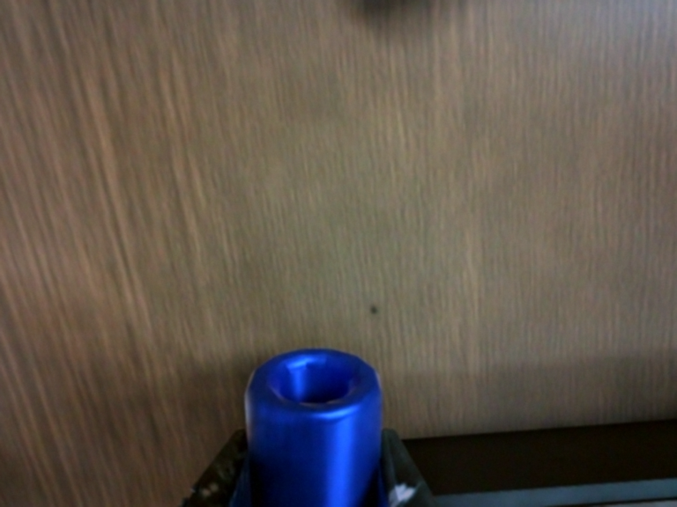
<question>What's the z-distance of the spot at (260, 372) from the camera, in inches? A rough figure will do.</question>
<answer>Roughly 4 in from the viewpoint.</answer>
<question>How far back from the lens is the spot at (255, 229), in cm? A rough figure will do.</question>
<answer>The spot at (255, 229) sits about 11 cm away.</answer>
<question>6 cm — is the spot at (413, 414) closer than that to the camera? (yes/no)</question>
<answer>no</answer>
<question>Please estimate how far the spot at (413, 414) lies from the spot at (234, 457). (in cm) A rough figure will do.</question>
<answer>My estimate is 5 cm.</answer>
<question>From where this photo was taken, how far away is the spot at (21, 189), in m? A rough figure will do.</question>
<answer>The camera is 0.11 m from the spot at (21, 189).</answer>
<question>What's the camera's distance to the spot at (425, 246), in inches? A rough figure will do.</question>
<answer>Depth: 5 in.</answer>
